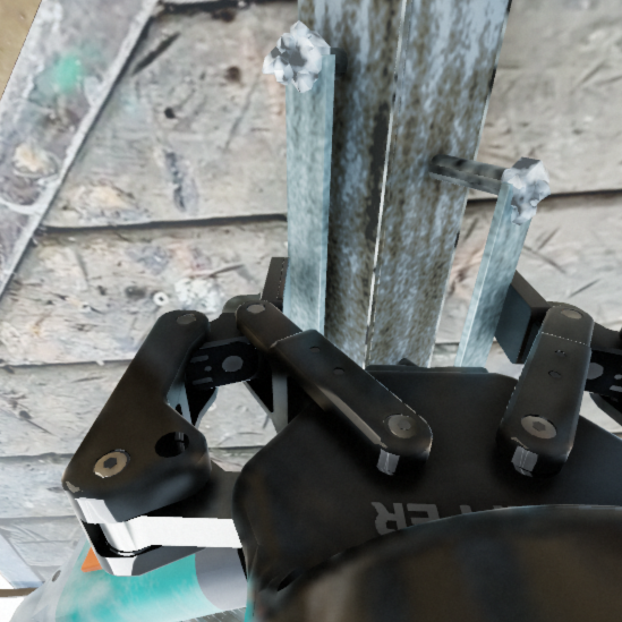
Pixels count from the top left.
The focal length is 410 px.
The camera sees the spot at column 227, row 361 at a depth of 115 mm.
The camera sees the spot at column 361, row 167 at a depth of 134 mm.
The spot at column 569, row 412 lies at roughly 76 mm from the camera.
distance from the spot at column 376, row 343 to the spot at column 368, row 116 is roughly 81 mm
The real-world distance between the spot at column 227, row 361 and the spot at column 572, row 365 is approximately 84 mm.
